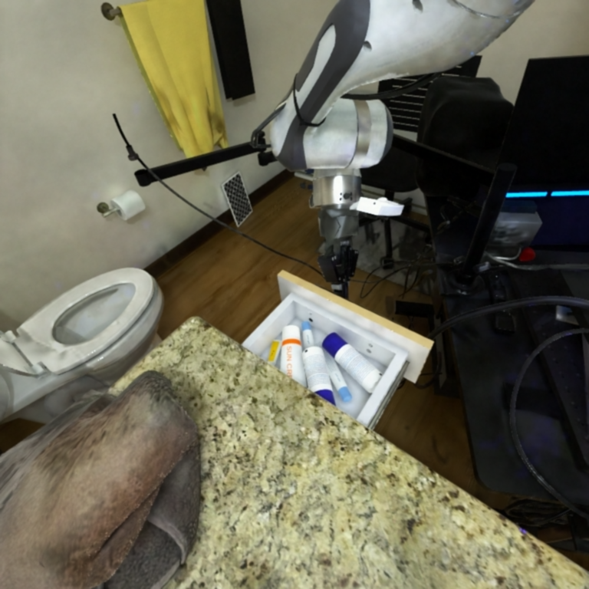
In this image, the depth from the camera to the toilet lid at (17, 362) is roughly three feet.
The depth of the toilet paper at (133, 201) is five feet.
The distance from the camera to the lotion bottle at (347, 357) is two feet.
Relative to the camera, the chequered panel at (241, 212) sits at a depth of seven feet.
